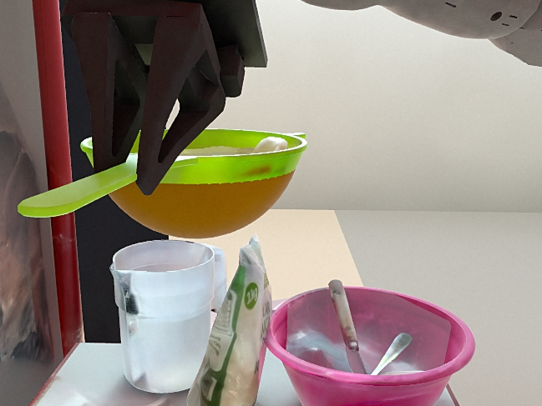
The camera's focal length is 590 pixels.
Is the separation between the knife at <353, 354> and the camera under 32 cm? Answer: Nope.
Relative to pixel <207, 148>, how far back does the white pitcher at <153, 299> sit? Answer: 23.8 cm, approximately.
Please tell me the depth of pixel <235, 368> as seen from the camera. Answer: Estimated at 63.5 cm.
